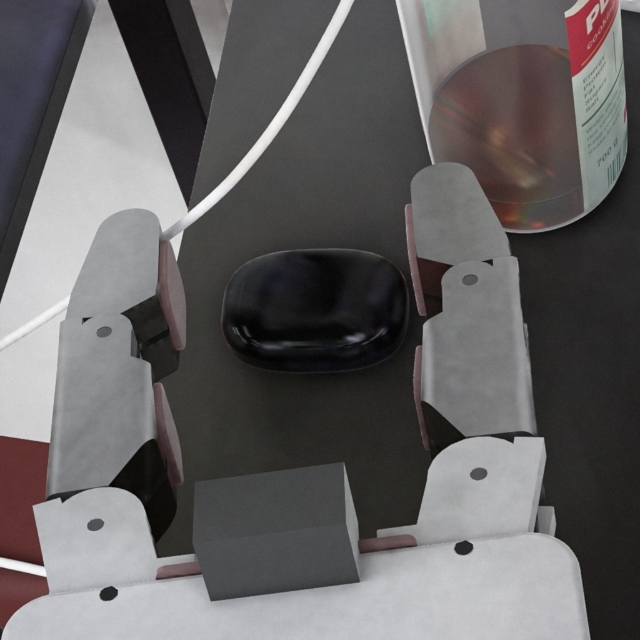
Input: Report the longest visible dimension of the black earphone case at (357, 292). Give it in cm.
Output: roughly 6.4 centimeters
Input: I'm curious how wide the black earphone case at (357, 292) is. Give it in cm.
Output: roughly 4.3 centimeters
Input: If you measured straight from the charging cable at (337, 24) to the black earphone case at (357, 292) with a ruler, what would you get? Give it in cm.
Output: roughly 10.2 centimeters
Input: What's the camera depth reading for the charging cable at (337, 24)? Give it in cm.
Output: roughly 66.5 centimeters
